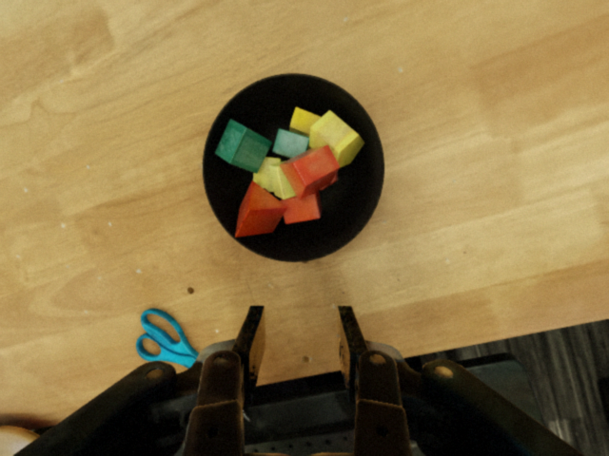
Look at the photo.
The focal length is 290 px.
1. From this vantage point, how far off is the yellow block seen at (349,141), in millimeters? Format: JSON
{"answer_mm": 259}
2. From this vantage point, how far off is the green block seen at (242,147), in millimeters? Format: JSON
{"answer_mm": 274}
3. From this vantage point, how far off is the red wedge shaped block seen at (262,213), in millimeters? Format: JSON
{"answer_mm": 275}
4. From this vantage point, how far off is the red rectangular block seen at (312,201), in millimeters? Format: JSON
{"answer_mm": 290}
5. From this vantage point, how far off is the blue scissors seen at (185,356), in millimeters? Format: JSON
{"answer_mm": 387}
